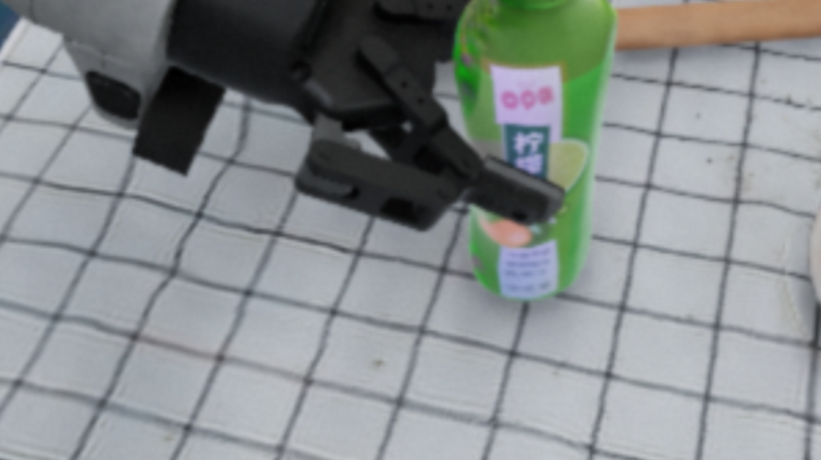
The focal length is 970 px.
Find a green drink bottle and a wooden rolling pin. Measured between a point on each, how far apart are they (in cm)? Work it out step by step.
Green drink bottle: pixel (524, 97), depth ≈ 35.8 cm
Wooden rolling pin: pixel (673, 34), depth ≈ 57.2 cm
Difference across the image ≈ 11.4 cm
Depth difference = 57.2 − 35.8 = 21.4 cm
Total distance = √(difference across the image² + depth difference²) = √(11.4² + 21.4²) = 24.2 cm
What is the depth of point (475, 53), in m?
0.361
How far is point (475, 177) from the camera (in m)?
0.386
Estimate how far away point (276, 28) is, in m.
0.358
